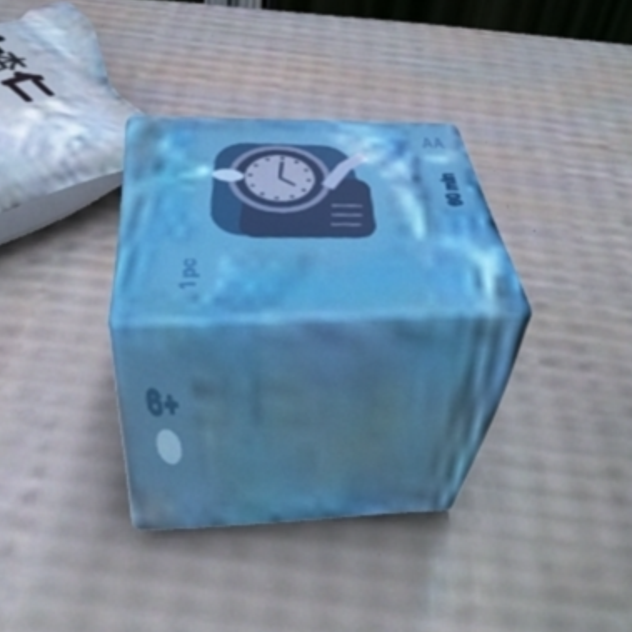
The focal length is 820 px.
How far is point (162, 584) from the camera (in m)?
0.20
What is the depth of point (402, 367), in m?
0.17
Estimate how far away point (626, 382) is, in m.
0.26
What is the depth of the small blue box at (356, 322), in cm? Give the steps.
Actual size ≈ 8.4 cm
Endpoints: (108, 322), (528, 322)
Size in pixels = 528 − 108 = 420 px
Depth = focal length × actual size / size in pixels = 820 × 8.4 / 420 = 16.4 cm
